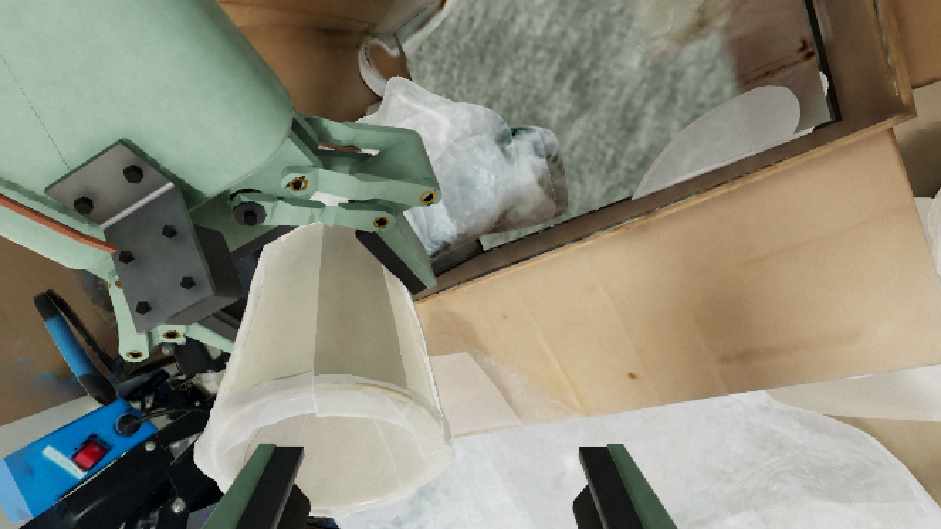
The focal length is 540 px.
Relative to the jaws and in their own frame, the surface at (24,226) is 4.7 inches left, 2.5 inches up and 0.8 inches forward.
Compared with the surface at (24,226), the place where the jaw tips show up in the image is lower.
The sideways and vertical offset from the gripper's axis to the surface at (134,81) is 2.9 inches left and 4.0 inches up.
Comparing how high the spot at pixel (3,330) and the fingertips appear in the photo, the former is higher.
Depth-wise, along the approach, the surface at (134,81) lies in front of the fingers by 0.4 inches.
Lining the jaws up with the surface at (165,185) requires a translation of 3.1 inches left and 2.9 inches up.
